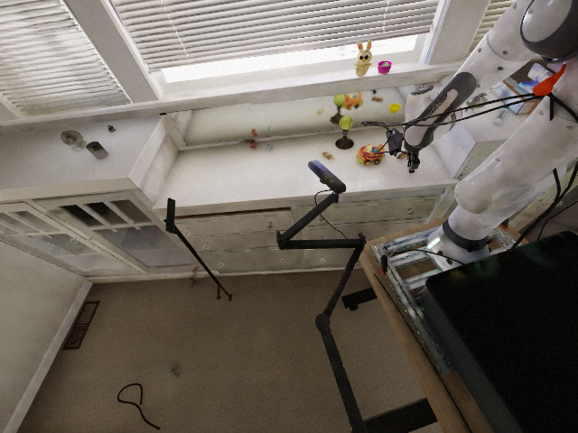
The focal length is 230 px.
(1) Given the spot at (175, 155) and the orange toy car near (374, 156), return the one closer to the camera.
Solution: orange toy car near (374, 156)
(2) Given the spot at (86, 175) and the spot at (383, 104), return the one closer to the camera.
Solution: spot at (86, 175)
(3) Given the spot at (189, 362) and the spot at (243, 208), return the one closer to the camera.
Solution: spot at (243, 208)
